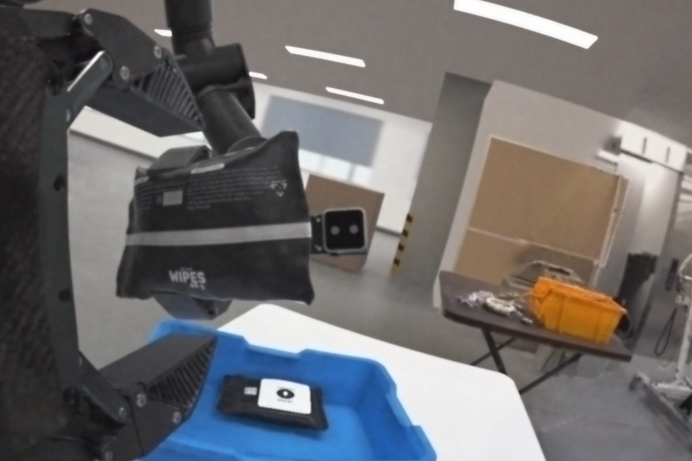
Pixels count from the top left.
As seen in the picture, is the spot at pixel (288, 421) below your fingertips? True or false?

True.

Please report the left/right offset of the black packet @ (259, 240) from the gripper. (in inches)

It's 1.1 in to the right.

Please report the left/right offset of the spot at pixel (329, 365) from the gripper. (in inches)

It's 0.5 in to the right.

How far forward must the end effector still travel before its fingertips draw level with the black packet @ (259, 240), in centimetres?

I'd say 0.6 cm.

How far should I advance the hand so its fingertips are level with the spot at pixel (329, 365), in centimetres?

34.8 cm.

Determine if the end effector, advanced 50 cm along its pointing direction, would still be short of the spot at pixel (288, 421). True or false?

false

